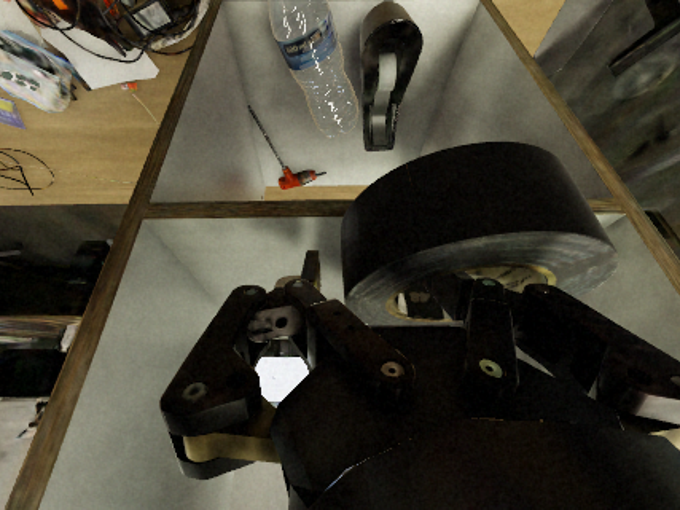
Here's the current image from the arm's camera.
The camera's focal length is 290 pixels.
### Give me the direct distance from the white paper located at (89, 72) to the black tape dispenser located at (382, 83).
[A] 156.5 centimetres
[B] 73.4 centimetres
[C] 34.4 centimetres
B

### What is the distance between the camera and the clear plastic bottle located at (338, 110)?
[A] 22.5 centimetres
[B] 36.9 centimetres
B

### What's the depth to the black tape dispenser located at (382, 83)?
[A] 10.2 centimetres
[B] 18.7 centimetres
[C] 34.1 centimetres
C

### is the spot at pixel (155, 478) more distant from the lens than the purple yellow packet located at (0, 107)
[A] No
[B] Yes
A

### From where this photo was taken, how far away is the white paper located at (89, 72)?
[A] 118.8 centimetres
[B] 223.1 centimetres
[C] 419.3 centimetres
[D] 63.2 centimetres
D

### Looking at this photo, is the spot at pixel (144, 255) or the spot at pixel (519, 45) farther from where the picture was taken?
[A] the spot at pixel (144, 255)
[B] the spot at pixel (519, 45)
B

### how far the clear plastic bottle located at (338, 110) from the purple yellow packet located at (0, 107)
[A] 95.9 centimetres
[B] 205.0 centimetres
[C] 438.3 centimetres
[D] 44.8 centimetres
A

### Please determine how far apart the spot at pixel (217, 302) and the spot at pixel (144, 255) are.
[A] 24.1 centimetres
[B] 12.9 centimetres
B

